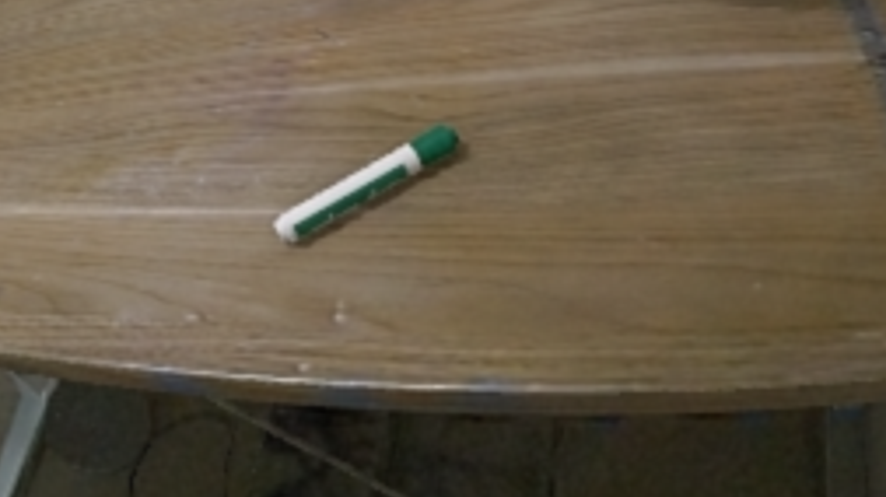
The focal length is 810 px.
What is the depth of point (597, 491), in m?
1.12
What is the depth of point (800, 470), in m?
1.05
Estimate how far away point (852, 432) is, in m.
1.03
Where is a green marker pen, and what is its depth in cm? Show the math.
Location: (411, 155)
Opposite edges: (280, 234), (455, 133)
Span in pixels = √((455 - 280)² + (234 - 133)²) = 202 px
Physical span ≈ 11.3 cm
Distance = focal length × physical span / span in pixels = 810 × 11.3 / 202 = 45.3 cm
